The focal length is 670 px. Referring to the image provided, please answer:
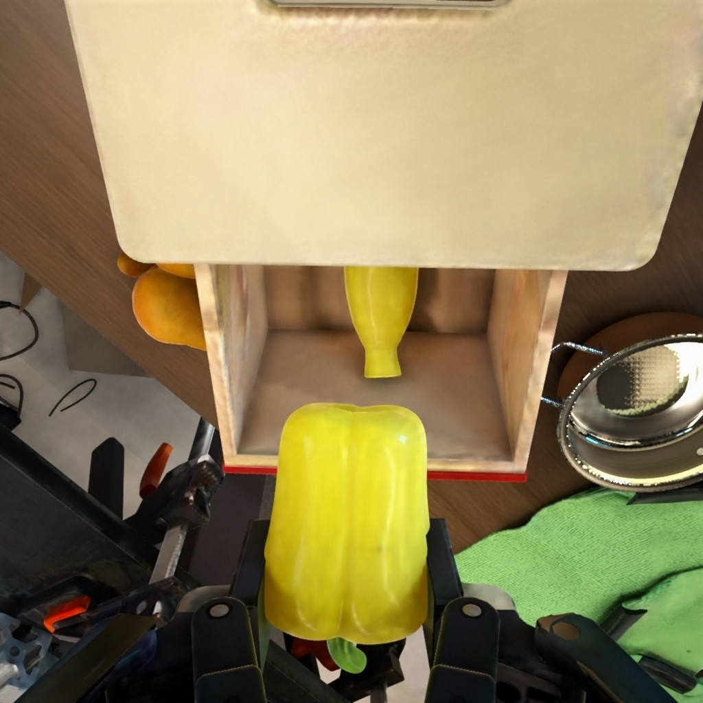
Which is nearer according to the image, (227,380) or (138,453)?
(227,380)

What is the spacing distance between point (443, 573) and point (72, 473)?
4.548ft

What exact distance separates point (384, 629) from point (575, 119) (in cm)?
13.0

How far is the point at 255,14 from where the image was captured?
0.152 meters

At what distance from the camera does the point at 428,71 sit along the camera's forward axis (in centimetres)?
15.8

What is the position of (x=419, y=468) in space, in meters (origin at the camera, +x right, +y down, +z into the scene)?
(0.017, 0.029, 0.166)

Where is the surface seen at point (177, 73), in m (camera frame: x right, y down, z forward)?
(-0.041, -0.066, 0.161)

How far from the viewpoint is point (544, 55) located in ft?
0.509

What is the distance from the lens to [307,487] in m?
0.161

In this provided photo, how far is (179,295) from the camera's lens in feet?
0.918

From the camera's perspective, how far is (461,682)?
120mm

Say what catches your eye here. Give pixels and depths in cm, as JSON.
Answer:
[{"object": "yellow banana", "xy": [393, 305], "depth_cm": 27.2}, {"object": "yellow pepper", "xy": [374, 592], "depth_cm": 15.7}]

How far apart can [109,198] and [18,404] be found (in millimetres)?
1254

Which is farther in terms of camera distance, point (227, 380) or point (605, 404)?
point (605, 404)

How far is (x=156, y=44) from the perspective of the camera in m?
0.157

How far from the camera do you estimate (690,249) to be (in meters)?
0.305

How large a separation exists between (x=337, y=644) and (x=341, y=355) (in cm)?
14.6

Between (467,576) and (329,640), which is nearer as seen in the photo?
(329,640)
